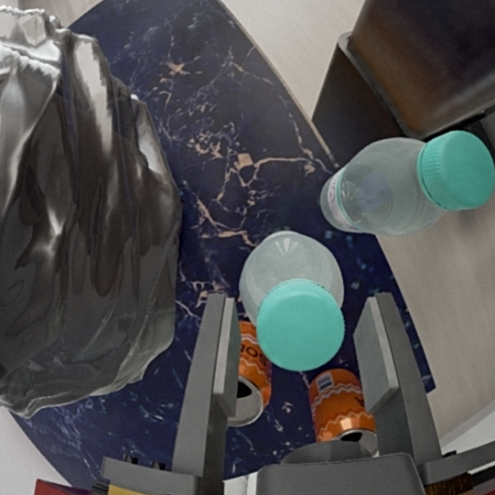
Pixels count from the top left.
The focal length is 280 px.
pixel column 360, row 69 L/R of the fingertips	right
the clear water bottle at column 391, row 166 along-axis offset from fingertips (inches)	2.4
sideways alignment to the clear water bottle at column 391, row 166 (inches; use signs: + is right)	1.9
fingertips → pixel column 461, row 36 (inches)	8.3
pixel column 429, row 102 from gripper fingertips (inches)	9.0
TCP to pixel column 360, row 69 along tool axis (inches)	10.6
